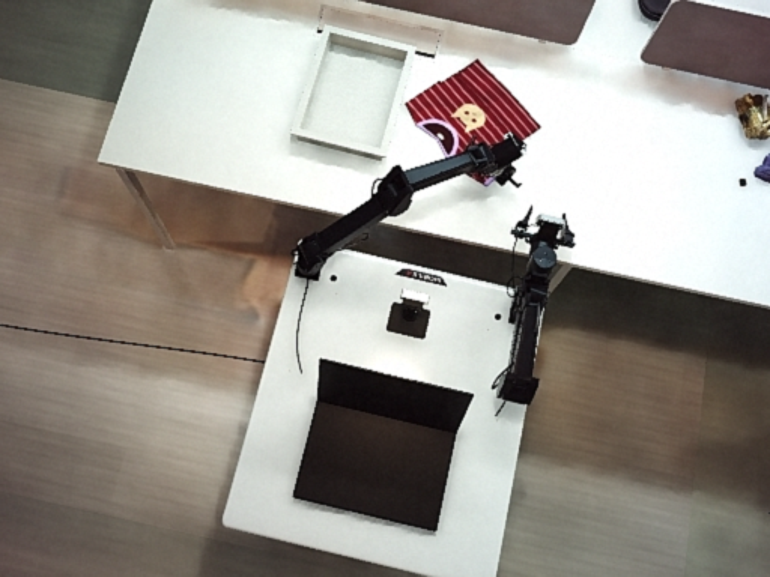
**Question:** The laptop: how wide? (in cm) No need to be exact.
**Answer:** 38

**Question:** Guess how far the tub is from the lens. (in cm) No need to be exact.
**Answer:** 252

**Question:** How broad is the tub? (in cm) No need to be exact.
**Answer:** 28

